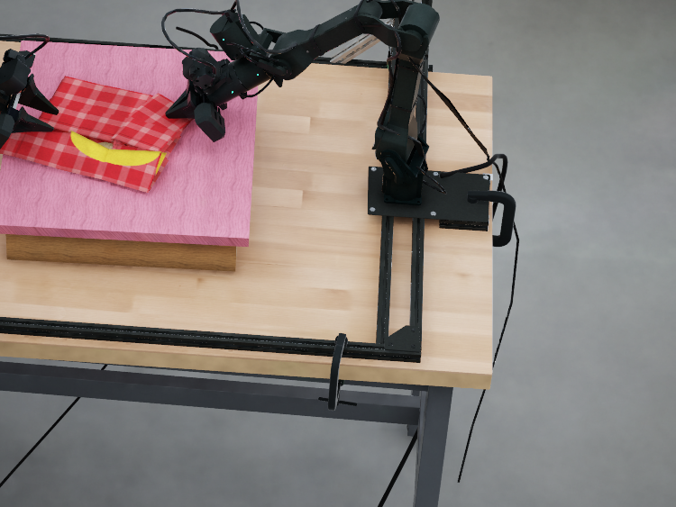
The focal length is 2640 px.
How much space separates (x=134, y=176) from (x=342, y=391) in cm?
71.0

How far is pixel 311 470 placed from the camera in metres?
5.31

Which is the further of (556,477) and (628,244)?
(628,244)

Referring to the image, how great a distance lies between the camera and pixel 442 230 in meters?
4.54

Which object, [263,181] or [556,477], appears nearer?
[263,181]

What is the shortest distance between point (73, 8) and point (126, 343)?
2151 millimetres

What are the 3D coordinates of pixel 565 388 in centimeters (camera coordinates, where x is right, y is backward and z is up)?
(47.5, -551.1, -28.2)

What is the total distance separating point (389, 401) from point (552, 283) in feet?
3.08

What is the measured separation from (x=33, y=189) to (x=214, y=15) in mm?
1975

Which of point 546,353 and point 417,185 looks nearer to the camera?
point 417,185

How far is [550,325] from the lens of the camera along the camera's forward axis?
5.64 metres

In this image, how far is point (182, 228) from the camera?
4.36 meters

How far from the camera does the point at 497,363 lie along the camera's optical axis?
555.1 centimetres

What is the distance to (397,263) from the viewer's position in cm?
447.6

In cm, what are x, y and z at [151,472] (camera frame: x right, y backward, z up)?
(-37.2, -528.2, -43.8)

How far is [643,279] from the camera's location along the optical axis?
5.76m

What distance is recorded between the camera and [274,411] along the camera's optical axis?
491.8 cm
